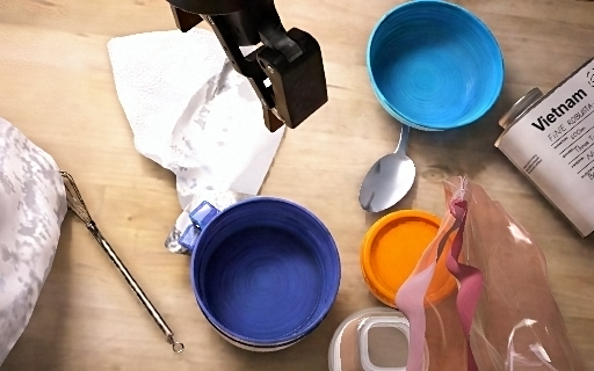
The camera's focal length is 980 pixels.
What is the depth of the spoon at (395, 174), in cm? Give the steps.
Physical size ≈ 3.6 cm
Edge pixels: (376, 161), (411, 185)
Size in pixels = √((411 - 376)² + (185 - 161)²) = 42 px
Distance from the camera = focal length × physical size / size in pixels = 980 × 3.6 / 42 = 84.0 cm
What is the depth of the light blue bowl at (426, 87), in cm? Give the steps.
Physical size ≈ 11.2 cm
Edge pixels: (368, 65), (503, 65)
Size in pixels = 503 - 368 = 135 px
Distance from the camera = focal length × physical size / size in pixels = 980 × 11.2 / 135 = 81.3 cm
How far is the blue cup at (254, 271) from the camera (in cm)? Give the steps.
Physical size ≈ 10.9 cm
Edge pixels: (190, 274), (340, 268)
Size in pixels = √((340 - 190)² + (274 - 268)²) = 150 px
Distance from the camera = focal length × physical size / size in pixels = 980 × 10.9 / 150 = 71.2 cm
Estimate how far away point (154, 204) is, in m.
0.795
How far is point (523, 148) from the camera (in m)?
0.784
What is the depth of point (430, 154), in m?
0.827
